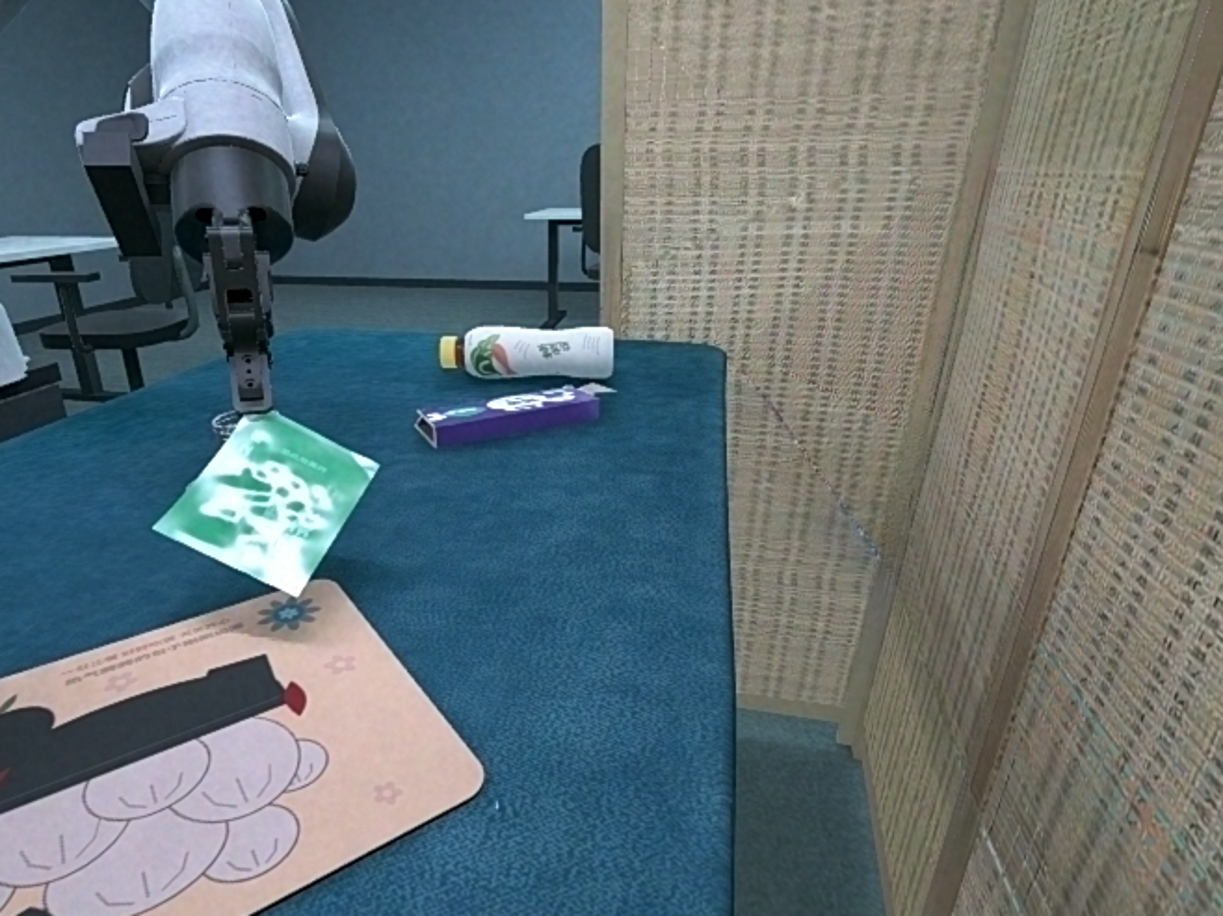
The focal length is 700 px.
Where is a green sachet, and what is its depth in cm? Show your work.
Location: (263, 493)
Edge pixels: (206, 466), (337, 532)
Size in pixels = sqrt((337 - 206)^2 + (532 - 466)^2) = 147 px
Actual size ≈ 8.5 cm
Depth = focal length * actual size / size in pixels = 700 * 8.5 / 147 = 40.5 cm
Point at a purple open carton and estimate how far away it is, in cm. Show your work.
Location: (465, 424)
Edge pixels: (418, 430), (598, 401)
Size in pixels = sqrt((598 - 418)^2 + (430 - 401)^2) = 182 px
Actual size ≈ 18.8 cm
Depth = focal length * actual size / size in pixels = 700 * 18.8 / 182 = 72.3 cm
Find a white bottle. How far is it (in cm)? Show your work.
Location: (580, 361)
Edge pixels: (455, 352), (612, 352)
Size in pixels = 612 - 455 = 157 px
Actual size ≈ 19.3 cm
Depth = focal length * actual size / size in pixels = 700 * 19.3 / 157 = 86.1 cm
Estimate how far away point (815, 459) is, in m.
1.10
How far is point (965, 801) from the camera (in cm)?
68.7
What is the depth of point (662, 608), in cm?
42.1
